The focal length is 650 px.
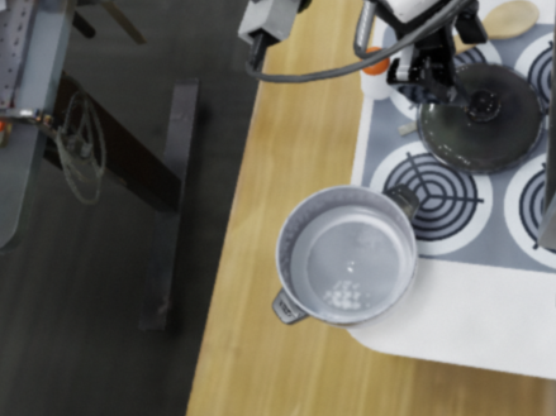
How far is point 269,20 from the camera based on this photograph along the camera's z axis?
17.34 inches

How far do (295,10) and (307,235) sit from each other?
0.248 m

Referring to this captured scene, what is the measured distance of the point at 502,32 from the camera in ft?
2.147

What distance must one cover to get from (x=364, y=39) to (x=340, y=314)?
0.284 meters

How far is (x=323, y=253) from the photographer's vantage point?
0.630 meters

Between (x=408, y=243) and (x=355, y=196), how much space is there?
0.068m

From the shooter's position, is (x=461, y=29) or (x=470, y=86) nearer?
(x=461, y=29)

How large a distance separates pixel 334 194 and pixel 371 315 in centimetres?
11.8

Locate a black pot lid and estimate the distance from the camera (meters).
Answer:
(502, 143), 0.607 meters

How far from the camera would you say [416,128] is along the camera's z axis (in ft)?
2.126

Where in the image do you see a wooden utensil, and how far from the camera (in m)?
(514,17), 0.659 m

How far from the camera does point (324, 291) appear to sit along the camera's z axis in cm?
61.8

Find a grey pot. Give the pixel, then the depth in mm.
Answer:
[360,277], 614 mm

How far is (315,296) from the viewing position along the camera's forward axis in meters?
0.619

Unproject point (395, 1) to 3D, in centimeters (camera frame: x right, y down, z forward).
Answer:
(6.6, -11.6, 36.3)

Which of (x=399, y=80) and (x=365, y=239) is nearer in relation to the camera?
(x=399, y=80)

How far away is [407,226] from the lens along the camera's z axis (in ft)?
1.865

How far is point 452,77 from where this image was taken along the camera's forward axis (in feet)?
1.652

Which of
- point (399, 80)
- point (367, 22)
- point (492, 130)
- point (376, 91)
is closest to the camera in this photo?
point (367, 22)

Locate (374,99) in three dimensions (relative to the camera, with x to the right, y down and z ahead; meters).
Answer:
(0.099, -0.112, 0.671)
